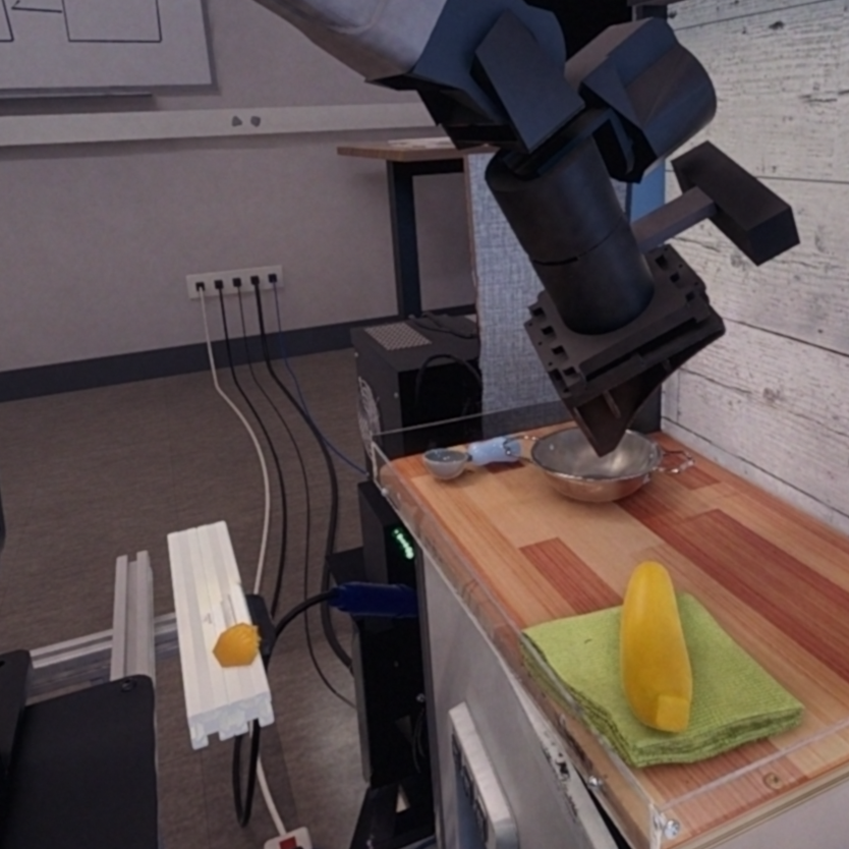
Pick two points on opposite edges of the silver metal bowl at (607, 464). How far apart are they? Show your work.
Physical size ≈ 11.6 cm
Edge pixels: (523, 460), (684, 469)
Size in the image = √((684 - 523)² + (469 - 460)²) = 161 px
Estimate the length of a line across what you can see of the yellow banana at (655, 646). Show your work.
Physical size ≈ 3.0 cm
Edge pixels: (620, 649), (685, 645)
Size in the image = √((685 - 620)² + (649 - 645)²) = 65 px
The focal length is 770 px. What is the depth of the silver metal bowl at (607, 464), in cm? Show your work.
Depth = focal length · physical size / size in the image = 770 · 11.6 / 161 = 55.5 cm
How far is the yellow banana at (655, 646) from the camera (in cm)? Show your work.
Depth = focal length · physical size / size in the image = 770 · 3.0 / 65 = 35.5 cm
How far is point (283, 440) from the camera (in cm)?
203.5
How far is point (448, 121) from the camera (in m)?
0.384
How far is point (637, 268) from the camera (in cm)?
40.9
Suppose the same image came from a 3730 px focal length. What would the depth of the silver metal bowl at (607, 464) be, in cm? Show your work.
Depth = focal length · physical size / size in the image = 3730 · 11.6 / 161 = 268.7 cm
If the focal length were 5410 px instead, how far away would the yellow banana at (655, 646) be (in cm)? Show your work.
Depth = focal length · physical size / size in the image = 5410 · 3.0 / 65 = 249.7 cm
